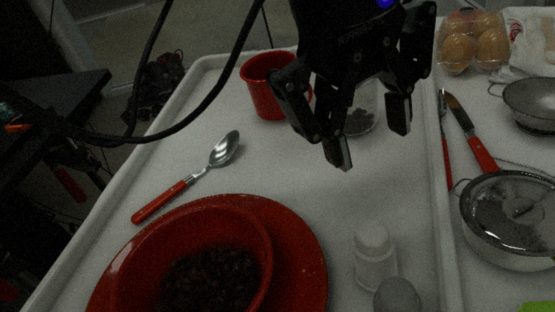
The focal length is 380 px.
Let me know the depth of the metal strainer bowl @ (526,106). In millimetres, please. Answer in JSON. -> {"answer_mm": 498}
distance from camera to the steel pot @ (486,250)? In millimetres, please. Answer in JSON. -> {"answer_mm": 355}
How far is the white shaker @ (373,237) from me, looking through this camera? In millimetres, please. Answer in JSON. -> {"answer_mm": 328}
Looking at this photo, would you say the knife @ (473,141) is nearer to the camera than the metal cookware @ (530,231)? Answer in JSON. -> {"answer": false}
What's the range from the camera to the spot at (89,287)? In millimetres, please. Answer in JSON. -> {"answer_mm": 449}
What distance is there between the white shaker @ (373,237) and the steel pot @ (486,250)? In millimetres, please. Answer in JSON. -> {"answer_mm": 117}
